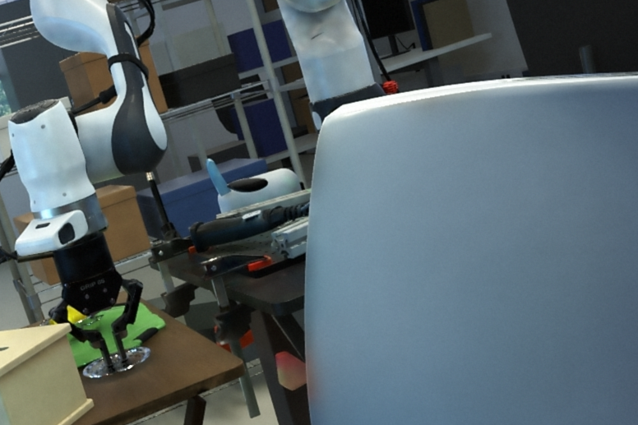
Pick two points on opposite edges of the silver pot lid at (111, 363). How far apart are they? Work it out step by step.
Real size ≈ 9.6 cm
Endpoints: (83, 373), (150, 351)
Size in pixels = √((150 - 83)² + (373 - 351)²) = 71 px
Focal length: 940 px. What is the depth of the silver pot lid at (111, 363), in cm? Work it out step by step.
Distance from the camera = focal length × real size / size in pixels = 940 × 9.6 / 71 = 127.1 cm
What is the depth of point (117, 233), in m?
2.820
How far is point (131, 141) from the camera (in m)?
1.232
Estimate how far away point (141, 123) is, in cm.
123.6
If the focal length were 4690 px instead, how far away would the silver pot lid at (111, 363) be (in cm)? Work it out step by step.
Distance from the camera = focal length × real size / size in pixels = 4690 × 9.6 / 71 = 634.1 cm
